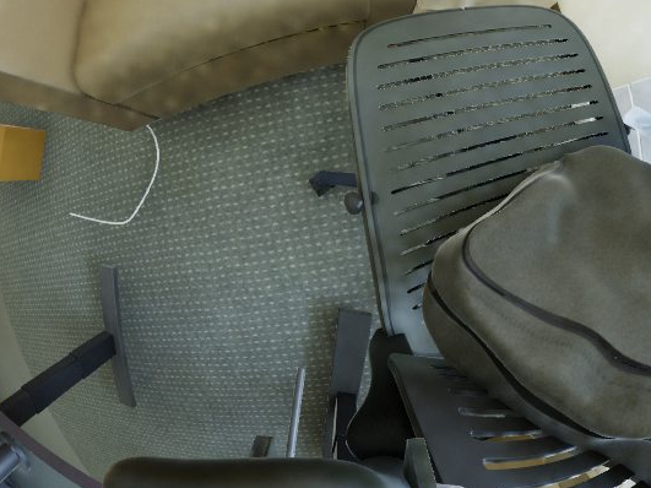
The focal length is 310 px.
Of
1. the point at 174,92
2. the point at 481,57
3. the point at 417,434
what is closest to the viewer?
the point at 417,434

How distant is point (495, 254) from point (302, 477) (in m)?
0.271

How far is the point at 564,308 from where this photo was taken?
20.5cm

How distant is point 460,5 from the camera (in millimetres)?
600

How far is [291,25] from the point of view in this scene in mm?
451

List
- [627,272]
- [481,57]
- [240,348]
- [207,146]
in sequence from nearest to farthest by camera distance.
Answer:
[627,272] < [481,57] < [207,146] < [240,348]

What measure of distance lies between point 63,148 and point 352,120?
1.181 meters

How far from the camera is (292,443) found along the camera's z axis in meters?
0.487

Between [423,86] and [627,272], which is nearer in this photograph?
[627,272]

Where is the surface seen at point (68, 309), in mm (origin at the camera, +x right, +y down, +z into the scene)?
(-1075, 284, 983)

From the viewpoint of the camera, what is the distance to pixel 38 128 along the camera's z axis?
860 millimetres

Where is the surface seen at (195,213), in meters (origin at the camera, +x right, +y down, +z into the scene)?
(-0.382, -0.084, 0.864)

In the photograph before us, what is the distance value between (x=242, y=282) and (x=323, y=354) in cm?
32.4

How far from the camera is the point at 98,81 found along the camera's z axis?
42.3cm

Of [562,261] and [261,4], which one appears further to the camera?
[261,4]

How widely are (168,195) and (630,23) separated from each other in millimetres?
1368

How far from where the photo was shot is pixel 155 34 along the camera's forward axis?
385mm

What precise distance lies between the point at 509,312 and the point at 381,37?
344mm

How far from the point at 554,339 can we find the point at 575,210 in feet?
0.588

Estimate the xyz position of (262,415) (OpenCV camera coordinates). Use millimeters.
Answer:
(-226, 599, 976)

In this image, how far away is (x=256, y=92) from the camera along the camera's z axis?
790 mm

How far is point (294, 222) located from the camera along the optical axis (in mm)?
847

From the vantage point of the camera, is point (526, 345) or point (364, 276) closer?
point (526, 345)
